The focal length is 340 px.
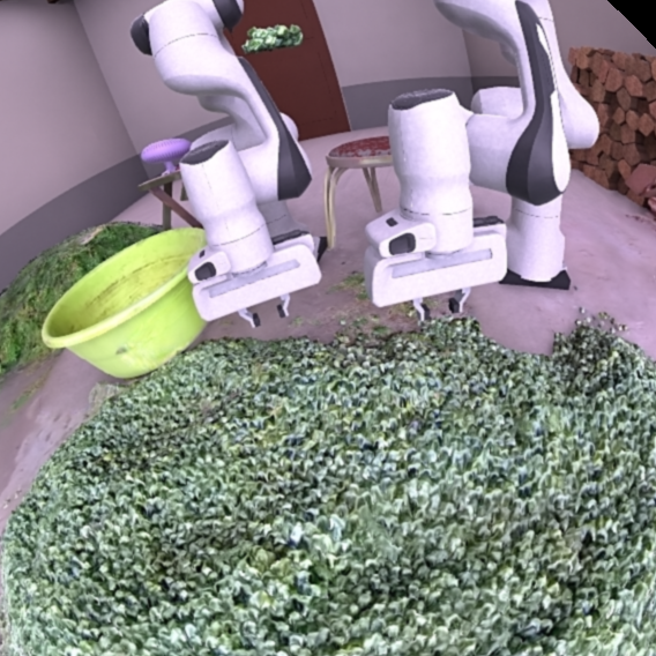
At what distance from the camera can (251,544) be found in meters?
0.303

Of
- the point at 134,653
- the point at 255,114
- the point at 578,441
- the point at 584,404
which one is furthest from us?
the point at 255,114

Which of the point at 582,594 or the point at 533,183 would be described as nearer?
the point at 582,594

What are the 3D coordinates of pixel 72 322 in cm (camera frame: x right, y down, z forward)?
(-65.3, -3.4, 69.7)

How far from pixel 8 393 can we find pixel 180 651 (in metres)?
1.138

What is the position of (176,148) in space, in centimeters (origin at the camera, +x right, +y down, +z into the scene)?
(-42.4, -54.8, 83.8)

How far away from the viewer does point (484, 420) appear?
0.394m

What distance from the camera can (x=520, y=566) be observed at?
238 millimetres

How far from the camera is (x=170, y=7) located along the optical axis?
0.321 metres

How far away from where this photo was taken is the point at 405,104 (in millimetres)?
288

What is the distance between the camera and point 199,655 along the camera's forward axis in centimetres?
19.3

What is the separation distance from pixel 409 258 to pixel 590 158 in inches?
65.06

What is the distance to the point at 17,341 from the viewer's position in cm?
89.4

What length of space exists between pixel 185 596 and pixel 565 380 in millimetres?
568

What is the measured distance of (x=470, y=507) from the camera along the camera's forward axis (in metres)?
0.316

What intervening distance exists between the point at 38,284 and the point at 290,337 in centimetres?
110.8

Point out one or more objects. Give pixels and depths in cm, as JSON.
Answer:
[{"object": "brown wooden folding stand", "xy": [165, 200], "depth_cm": 103.0}, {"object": "round patterned seat", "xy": [377, 148], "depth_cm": 66.5}]

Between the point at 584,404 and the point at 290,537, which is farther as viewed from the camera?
the point at 584,404
